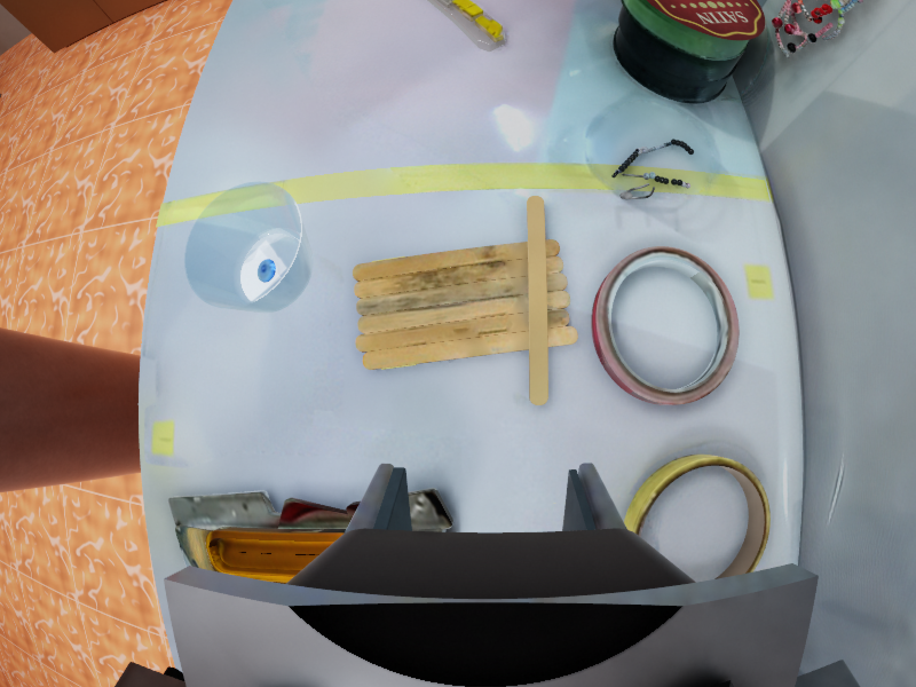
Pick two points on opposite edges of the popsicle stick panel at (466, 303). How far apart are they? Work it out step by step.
Actual span ≈ 8.9 cm
Opposite edges: (361, 316), (528, 296)
Span in pixels = √((528 - 361)² + (316 - 296)²) = 168 px
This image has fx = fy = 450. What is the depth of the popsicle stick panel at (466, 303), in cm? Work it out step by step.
Depth = focal length × actual span / span in pixels = 450 × 8.9 / 168 = 23.8 cm
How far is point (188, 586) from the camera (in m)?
0.01
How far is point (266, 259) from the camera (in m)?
0.23
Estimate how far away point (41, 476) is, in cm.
30.3
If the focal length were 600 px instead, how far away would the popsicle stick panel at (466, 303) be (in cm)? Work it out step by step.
Depth = focal length × actual span / span in pixels = 600 × 8.9 / 168 = 31.8 cm
